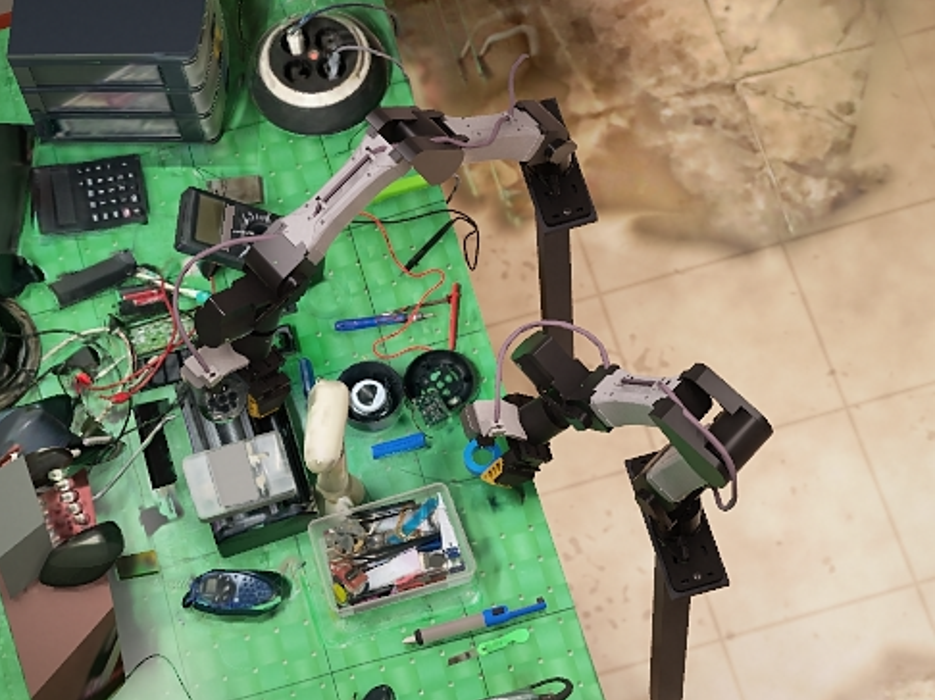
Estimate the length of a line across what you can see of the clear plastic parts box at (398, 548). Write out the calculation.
Real size ≈ 20.3 cm
Opposite edges: (319, 572), (463, 529)
Apparent size = √((463 - 319)² + (572 - 529)²) = 150 px
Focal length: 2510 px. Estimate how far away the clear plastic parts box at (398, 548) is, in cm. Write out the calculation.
Distance = focal length · real size / apparent size = 2510 · 20.3 / 150 = 339.7 cm
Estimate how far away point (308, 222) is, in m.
3.238
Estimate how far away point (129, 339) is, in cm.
356.4
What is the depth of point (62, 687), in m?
3.257
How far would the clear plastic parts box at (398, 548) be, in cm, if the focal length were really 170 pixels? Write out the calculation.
Distance = focal length · real size / apparent size = 170 · 20.3 / 150 = 23.0 cm
